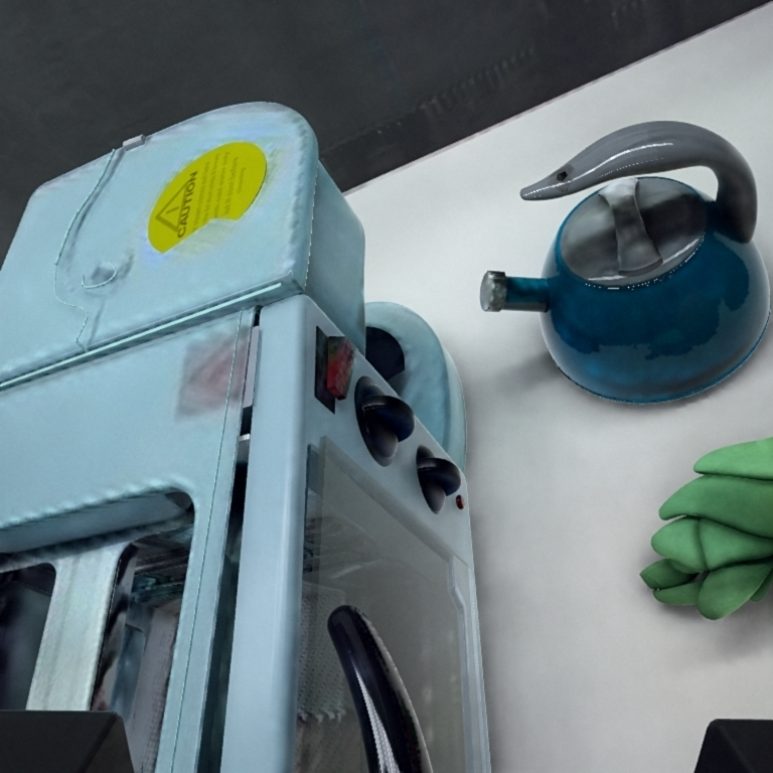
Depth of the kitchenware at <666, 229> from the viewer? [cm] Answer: 35.4 cm
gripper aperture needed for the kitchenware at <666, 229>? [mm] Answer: 71 mm
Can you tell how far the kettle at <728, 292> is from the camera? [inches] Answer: 13.9 in
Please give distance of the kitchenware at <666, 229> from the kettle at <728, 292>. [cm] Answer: 4.3 cm
